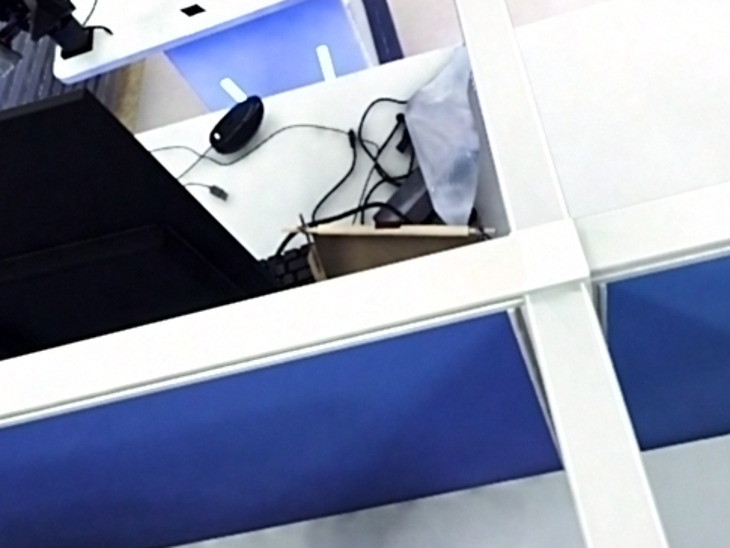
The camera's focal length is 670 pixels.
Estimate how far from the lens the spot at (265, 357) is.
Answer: 36.8 cm
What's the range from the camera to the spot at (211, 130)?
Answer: 104.7 cm
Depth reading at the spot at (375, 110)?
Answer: 100.6 cm
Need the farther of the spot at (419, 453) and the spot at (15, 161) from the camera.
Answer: the spot at (419, 453)
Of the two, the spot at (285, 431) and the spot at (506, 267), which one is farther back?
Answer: the spot at (285, 431)
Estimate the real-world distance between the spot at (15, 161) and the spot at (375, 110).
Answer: 60.8 cm
